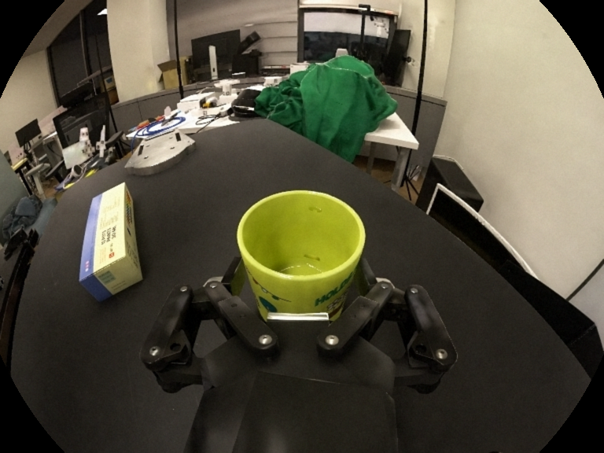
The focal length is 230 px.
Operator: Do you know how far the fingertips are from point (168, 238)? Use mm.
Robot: approx 199 mm
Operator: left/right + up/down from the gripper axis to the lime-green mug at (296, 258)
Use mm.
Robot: Go 3 mm to the left and 22 mm down.
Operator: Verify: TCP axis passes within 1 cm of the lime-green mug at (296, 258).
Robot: no
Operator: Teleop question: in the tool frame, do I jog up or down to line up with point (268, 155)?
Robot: For pointing at point (268, 155), the required vertical shift in the end effector's frame is up.
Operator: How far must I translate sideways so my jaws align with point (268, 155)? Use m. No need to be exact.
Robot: Around 0.07 m to the left.
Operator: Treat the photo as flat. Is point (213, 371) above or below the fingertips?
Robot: Point (213, 371) appears below the fingertips in the photo.
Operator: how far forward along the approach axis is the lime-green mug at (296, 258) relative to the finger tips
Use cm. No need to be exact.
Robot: Roughly 5 cm ahead of the tips.
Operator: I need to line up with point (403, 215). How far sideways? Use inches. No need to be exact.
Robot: 6 in to the right, more or less.
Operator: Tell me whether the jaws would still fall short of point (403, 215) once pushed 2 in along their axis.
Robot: yes
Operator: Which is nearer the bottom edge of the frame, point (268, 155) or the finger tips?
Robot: The finger tips are nearer the bottom of the frame than point (268, 155).
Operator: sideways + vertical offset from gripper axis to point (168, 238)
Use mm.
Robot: The in-plane displacement from the gripper axis to point (168, 238) amounts to 179 mm to the left and 20 mm down.
